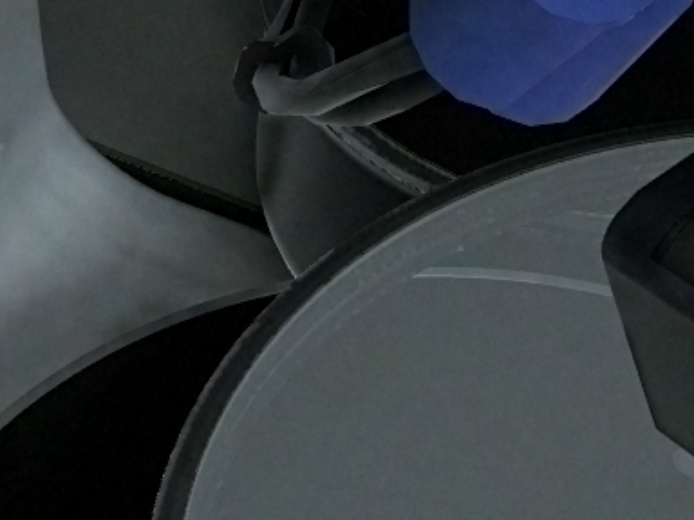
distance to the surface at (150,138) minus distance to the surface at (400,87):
21 inches
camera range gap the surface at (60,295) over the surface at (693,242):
16 inches
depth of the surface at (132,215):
40 inches
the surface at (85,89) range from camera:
42 inches
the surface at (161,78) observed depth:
42 inches
